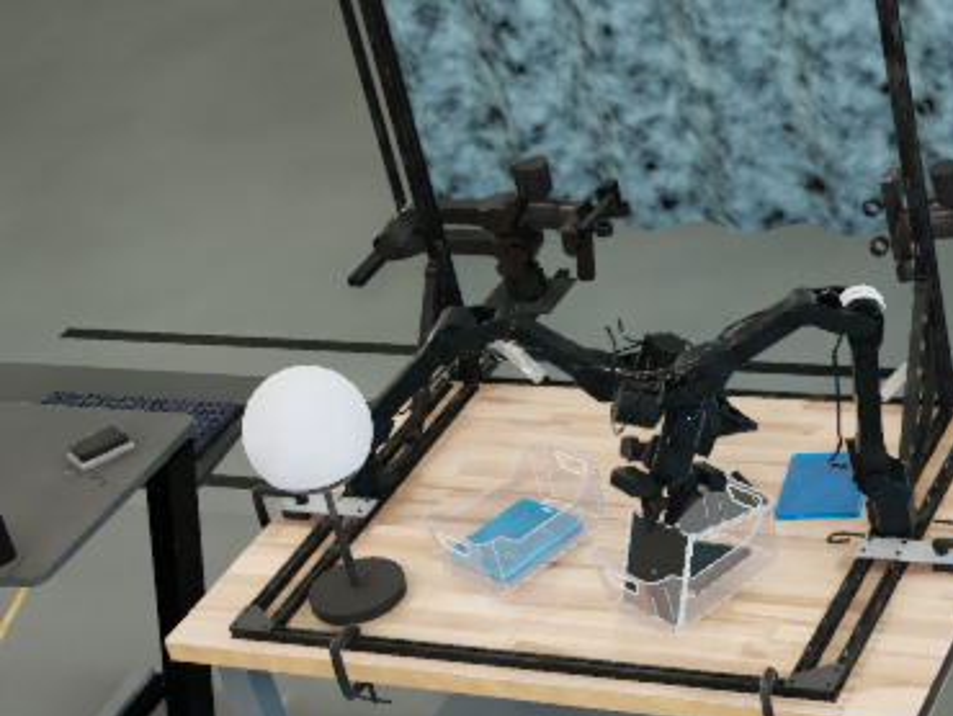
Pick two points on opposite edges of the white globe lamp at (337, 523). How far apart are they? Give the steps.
Actual size ≈ 42.0 cm
Edges: (286, 368), (370, 620)
Size in the image = √((370 - 286)² + (620 - 368)²) = 266 px
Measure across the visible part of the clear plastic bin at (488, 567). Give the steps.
Actual size ≈ 28.8 cm
Edges: (444, 568), (597, 464)
Size in the image = √((597 - 444)² + (568 - 464)²) = 185 px
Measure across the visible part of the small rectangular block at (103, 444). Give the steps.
Actual size ≈ 10.0 cm
Edges: (72, 460), (125, 434)
Size in the image = √((125 - 72)² + (460 - 434)²) = 59 px
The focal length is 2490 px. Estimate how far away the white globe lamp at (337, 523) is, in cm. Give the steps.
Depth = focal length × actual size / size in the image = 2490 × 42.0 / 266 = 393.2 cm
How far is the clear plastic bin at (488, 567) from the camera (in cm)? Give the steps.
Depth = focal length × actual size / size in the image = 2490 × 28.8 / 185 = 387.6 cm
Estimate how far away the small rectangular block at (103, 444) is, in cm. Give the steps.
Depth = focal length × actual size / size in the image = 2490 × 10.0 / 59 = 422.0 cm
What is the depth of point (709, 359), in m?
3.520
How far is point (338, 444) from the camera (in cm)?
365.3
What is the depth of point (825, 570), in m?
3.708
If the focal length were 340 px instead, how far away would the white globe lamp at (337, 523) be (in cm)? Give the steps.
Depth = focal length × actual size / size in the image = 340 × 42.0 / 266 = 53.7 cm
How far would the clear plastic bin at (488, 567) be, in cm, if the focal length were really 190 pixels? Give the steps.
Depth = focal length × actual size / size in the image = 190 × 28.8 / 185 = 29.6 cm
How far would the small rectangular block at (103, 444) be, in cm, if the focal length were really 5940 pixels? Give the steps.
Depth = focal length × actual size / size in the image = 5940 × 10.0 / 59 = 1006.8 cm
